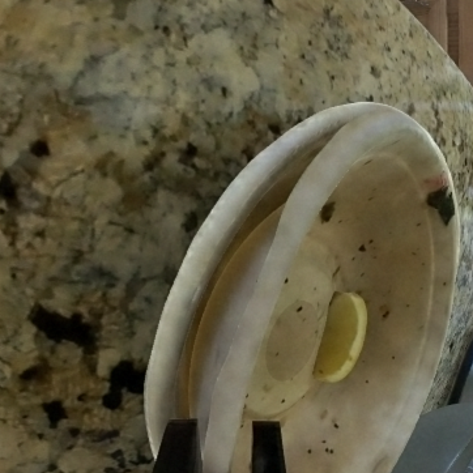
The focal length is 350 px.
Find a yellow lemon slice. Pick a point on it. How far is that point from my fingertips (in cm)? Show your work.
Where the fingertips would meet: at (225, 449), depth ≈ 8.1 cm
Yellow lemon slice: at (352, 332), depth ≈ 18.8 cm
Ahead = object depth − fingertip depth = 18.8 − 8.1 = 10.7 cm
Right of the fingertips ≈ 6.5 cm
Down from the fingertips ≈ -1.2 cm
Distance = √(ahead² + right² + down²) = √(10.7² + 6.5² + (-1.2)²) = 12.6 cm
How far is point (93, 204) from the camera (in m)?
0.12
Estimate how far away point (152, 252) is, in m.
0.14
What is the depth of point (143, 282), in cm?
14.1
